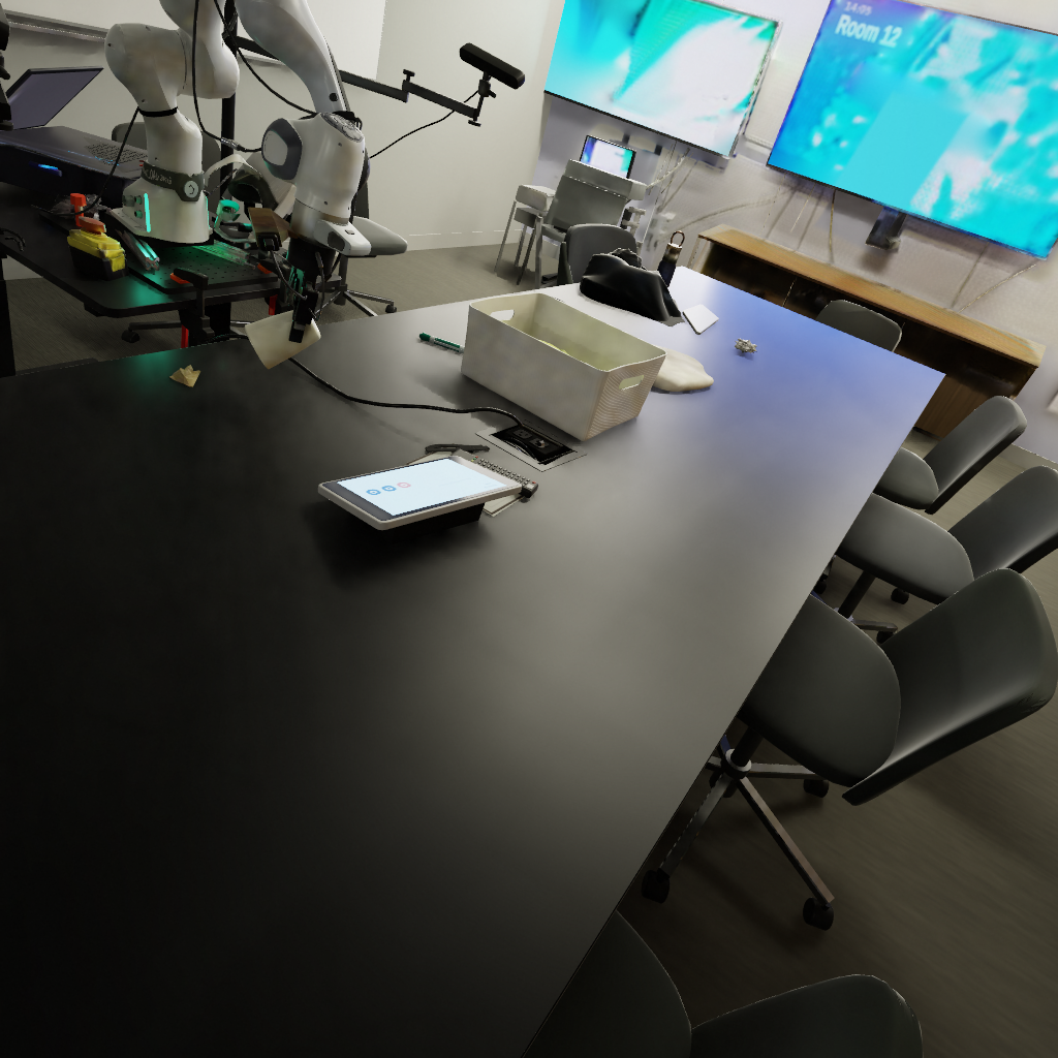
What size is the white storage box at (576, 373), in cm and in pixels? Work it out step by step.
Real span ≈ 43.7 cm
Edges: (468, 322), (642, 404)
Apparent span = sqrt((642 - 468)^2 + (404 - 322)^2) = 192 px
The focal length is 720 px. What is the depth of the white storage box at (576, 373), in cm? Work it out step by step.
Depth = focal length * real span / apparent span = 720 * 43.7 / 192 = 163.9 cm
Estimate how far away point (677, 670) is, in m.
1.013
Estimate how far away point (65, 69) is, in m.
1.698
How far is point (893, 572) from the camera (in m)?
1.954
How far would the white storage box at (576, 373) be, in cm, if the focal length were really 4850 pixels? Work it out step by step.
Depth = focal length * real span / apparent span = 4850 * 43.7 / 192 = 1103.9 cm
